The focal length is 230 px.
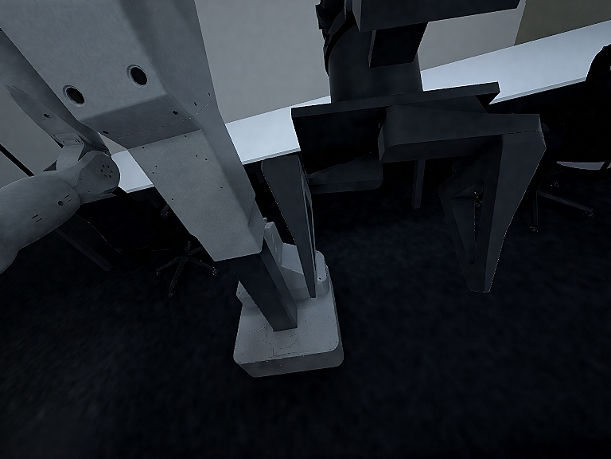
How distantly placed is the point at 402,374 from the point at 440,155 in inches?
49.31

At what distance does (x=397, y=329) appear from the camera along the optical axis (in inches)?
48.40

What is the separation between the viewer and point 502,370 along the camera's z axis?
1.006 metres

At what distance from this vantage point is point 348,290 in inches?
58.00

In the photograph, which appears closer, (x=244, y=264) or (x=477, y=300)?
(x=244, y=264)

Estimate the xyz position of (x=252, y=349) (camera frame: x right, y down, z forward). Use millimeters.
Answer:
(-247, 559, 1070)

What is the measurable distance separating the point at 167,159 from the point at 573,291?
6.131 feet

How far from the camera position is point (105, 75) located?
0.369 m

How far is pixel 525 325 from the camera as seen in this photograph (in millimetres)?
1110

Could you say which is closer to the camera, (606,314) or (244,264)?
(244,264)

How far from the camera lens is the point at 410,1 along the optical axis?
0.062 meters

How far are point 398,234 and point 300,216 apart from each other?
1.757 m

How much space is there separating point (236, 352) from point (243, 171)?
855 millimetres

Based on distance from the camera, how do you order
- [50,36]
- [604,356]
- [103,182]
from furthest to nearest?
[604,356] > [103,182] > [50,36]

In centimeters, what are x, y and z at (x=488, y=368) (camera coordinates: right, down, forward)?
(81.4, 61.9, 102.1)

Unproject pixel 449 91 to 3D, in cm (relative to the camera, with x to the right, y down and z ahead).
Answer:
(7.1, -6.8, 11.3)

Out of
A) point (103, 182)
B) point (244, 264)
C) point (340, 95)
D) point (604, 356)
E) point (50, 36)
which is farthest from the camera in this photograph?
point (604, 356)

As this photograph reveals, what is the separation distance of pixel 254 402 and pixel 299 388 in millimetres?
234

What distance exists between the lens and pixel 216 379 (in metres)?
1.249

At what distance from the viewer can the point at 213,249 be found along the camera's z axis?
0.712 meters

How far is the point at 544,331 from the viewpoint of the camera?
1076mm

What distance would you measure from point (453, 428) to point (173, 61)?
1460 mm

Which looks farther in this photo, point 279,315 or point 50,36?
point 279,315
